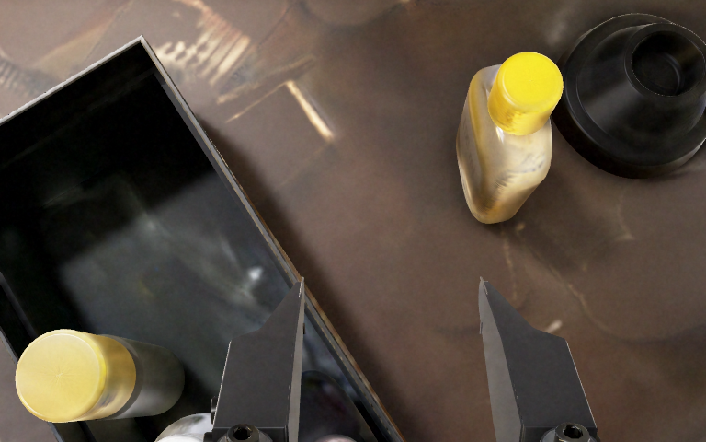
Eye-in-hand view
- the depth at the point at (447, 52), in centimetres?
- 42.7 cm, roughly.
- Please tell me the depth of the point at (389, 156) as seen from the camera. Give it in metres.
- Estimated at 0.417 m.
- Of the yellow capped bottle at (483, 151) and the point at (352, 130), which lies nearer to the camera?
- The yellow capped bottle at (483, 151) is closer.
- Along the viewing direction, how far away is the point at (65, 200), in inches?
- It's roughly 16.2 in from the lens.
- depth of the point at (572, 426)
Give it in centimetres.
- Roughly 13.5 cm.
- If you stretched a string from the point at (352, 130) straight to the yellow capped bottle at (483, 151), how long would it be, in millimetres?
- Roughly 104 mm in a straight line.
